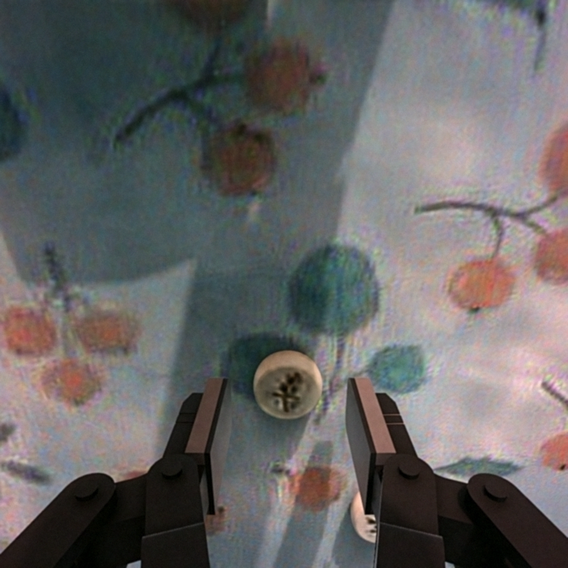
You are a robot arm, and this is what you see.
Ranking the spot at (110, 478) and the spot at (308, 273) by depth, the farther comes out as the spot at (308, 273).
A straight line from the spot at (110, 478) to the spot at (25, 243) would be 0.083 m long.
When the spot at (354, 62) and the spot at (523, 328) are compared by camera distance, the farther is the spot at (523, 328).
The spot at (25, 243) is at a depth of 0.140 m.
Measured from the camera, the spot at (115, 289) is 0.147 m away.
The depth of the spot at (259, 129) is 0.128 m.
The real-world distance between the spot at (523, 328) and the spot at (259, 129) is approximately 0.114 m.
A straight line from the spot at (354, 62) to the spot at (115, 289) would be 0.104 m long.
